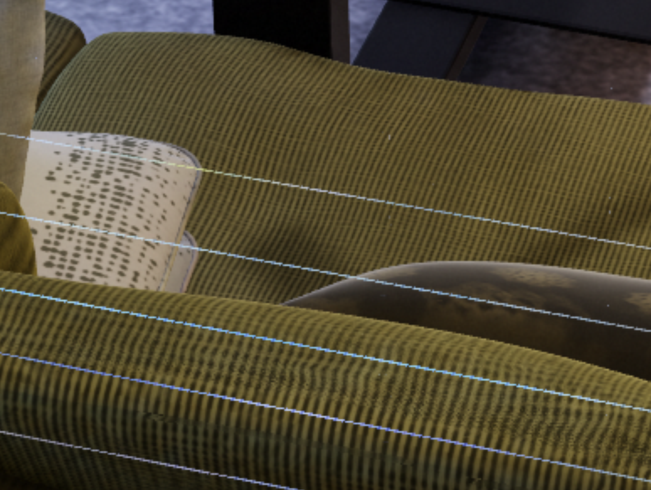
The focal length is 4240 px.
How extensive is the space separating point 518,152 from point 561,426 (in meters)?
0.89

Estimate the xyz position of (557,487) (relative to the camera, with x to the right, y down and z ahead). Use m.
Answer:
(0.128, 0.134, 2.341)

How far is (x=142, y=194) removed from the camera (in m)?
3.02

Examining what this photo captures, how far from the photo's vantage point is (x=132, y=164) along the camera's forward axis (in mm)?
3036

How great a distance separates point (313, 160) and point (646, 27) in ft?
2.17

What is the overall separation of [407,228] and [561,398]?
814mm

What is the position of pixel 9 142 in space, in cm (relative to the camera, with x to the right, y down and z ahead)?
(-20.6, -6.7, 276.3)

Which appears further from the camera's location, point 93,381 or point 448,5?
point 448,5

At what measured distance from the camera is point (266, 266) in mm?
3148

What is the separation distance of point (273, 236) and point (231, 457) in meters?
0.79

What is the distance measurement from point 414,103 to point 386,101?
0.073 ft

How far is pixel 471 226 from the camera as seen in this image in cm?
316.8

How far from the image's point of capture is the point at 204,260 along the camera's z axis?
315.3 centimetres

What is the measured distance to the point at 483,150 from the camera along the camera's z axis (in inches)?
127.01

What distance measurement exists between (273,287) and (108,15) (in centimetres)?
99.1

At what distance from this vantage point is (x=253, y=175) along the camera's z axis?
10.566 feet

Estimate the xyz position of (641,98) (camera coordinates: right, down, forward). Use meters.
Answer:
(0.294, -0.136, 3.955)

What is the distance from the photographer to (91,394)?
94.97 inches

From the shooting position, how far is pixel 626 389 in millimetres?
2365
